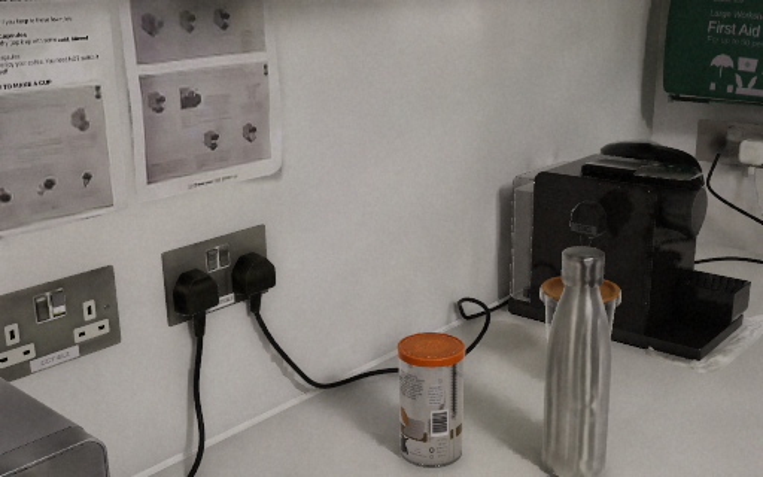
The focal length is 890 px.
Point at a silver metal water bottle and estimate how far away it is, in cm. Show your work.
Position in the image: (580, 425)
Edge pixels: (545, 380), (610, 383)
Span in the image = sqrt((610 - 545)^2 + (383 - 380)^2) = 65 px
Real span ≈ 6.8 cm
Depth = focal length * real span / span in the image = 890 * 6.8 / 65 = 93.1 cm
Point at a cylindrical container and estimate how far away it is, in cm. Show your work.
Position in the image: (420, 430)
Edge pixels: (399, 413), (463, 413)
Span in the image = 463 - 399 = 64 px
Real span ≈ 7.1 cm
Depth = focal length * real span / span in the image = 890 * 7.1 / 64 = 98.7 cm
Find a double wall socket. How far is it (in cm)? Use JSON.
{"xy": [91, 303], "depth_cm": 89.6}
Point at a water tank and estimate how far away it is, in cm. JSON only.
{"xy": [522, 210], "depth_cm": 138.0}
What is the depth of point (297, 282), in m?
1.11
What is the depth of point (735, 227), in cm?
173.6
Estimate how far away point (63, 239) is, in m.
0.86
